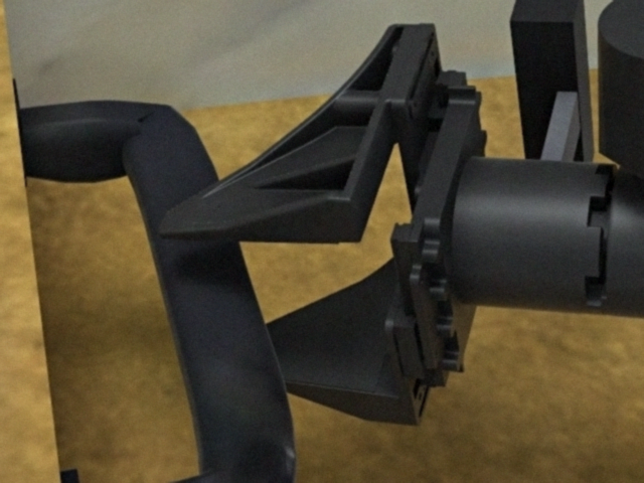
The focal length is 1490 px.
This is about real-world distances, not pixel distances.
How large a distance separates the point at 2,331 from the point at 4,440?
0.040 m

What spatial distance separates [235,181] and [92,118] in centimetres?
9.2

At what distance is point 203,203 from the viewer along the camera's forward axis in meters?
0.547

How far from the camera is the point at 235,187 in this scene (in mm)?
549

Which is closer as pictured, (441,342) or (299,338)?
(441,342)

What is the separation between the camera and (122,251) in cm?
78.3

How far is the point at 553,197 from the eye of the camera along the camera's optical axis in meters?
0.537

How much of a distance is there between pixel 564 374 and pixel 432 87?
0.754 ft

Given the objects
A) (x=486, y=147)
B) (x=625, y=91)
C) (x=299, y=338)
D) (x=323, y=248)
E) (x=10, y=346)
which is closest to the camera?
(x=10, y=346)

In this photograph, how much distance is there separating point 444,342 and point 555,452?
180 millimetres

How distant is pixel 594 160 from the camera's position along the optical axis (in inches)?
33.80

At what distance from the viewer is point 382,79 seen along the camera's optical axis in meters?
0.570

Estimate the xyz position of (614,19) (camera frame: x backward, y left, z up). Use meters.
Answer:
(-0.500, -0.098, 0.074)

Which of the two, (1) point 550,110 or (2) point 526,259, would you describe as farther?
(1) point 550,110

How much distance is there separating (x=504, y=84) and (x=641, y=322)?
0.187 metres

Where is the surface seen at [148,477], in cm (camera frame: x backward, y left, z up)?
(-69.3, 8.1, -11.0)

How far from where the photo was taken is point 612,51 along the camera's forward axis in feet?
1.599

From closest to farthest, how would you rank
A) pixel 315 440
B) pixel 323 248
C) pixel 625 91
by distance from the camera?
1. pixel 625 91
2. pixel 315 440
3. pixel 323 248

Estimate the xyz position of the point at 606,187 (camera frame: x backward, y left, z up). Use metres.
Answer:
(-0.536, -0.102, 0.019)

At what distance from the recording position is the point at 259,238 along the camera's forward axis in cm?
53.0

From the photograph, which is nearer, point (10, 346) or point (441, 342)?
point (10, 346)

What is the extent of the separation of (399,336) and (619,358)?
0.248 meters

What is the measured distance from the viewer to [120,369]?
28.84 inches
